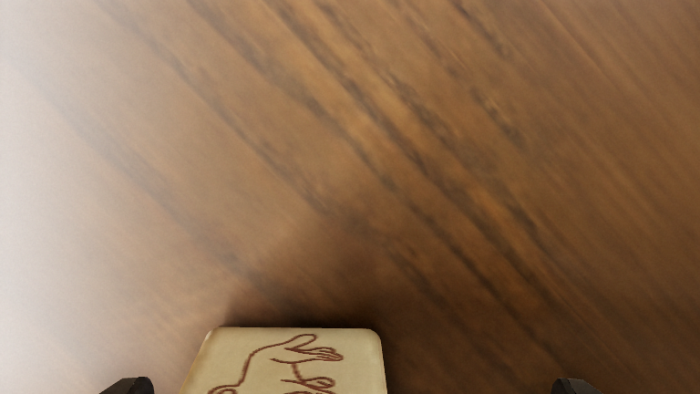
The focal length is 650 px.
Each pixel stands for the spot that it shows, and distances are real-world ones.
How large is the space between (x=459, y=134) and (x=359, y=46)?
0.021 meters

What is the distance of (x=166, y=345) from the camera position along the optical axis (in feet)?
0.364

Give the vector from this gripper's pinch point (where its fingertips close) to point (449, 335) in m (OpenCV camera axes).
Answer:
(0.017, -0.008, 0.015)

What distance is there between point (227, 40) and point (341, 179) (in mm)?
28

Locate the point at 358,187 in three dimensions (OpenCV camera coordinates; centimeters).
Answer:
(0.1, -0.2, 10.5)

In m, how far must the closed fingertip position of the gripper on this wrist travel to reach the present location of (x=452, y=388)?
0.024

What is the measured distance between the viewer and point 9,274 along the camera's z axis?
0.354ft

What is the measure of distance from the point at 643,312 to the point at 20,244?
10.5 cm

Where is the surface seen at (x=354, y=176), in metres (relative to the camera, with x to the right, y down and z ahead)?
(0.001, -0.003, 0.105)

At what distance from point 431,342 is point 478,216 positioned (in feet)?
0.077

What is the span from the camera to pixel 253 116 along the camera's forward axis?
10.2 cm

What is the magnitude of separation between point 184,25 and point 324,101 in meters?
0.024

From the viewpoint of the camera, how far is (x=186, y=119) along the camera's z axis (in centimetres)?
10.2

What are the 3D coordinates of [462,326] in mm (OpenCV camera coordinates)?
(19, 22, 111)

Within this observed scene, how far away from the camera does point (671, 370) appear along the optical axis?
11.3 centimetres

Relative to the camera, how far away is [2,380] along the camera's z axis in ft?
0.368

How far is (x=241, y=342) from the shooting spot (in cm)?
10.4

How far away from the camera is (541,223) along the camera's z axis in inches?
4.20

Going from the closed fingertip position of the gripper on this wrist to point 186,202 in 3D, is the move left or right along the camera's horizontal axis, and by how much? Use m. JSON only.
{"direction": "left", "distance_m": 0.027}

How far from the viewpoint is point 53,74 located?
10.1 centimetres

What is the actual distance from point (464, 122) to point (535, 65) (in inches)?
0.55
